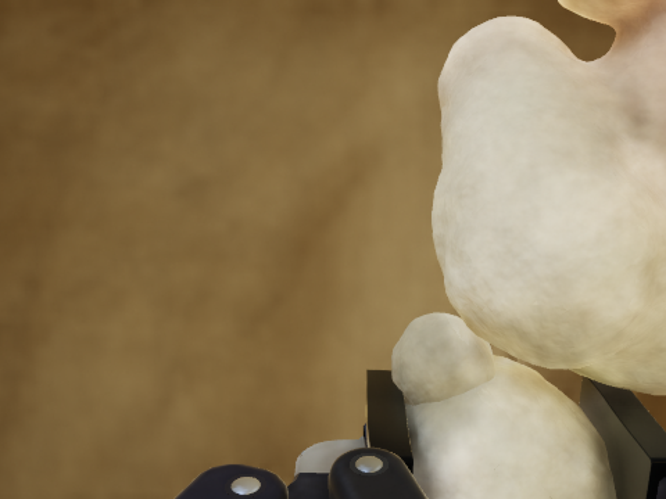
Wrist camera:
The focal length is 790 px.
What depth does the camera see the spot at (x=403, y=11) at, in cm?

Estimated at 24.8 centimeters.

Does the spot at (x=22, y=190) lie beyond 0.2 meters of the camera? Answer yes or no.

Yes

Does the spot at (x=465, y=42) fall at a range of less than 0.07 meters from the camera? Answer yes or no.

No

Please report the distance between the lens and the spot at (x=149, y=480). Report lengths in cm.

The depth is 24.2 centimeters.

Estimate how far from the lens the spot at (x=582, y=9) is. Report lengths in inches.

The spot at (x=582, y=9) sits about 5.7 inches away.

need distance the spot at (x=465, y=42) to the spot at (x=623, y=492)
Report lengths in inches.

Straight line: 3.6 inches.

